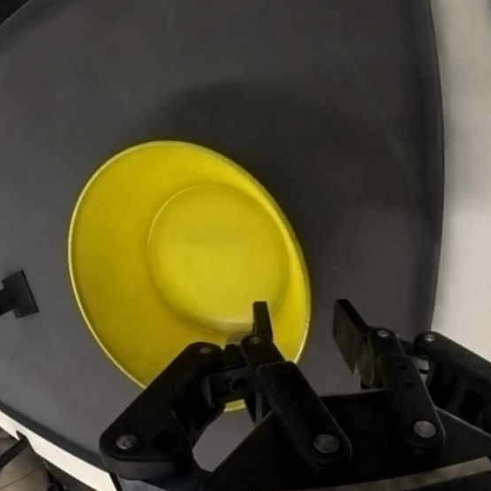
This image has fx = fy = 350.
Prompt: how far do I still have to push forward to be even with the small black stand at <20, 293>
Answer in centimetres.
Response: About 21.2 cm

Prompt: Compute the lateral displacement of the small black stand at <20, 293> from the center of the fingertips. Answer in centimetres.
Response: Left 31.4 cm

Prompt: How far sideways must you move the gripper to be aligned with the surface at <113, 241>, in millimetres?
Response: Left 126 mm

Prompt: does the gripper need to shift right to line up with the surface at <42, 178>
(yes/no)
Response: No

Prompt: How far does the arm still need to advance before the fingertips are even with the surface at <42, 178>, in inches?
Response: About 7.1 in

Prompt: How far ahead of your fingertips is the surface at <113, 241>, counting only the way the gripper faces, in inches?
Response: About 3.7 in

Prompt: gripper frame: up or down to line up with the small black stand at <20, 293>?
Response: Down

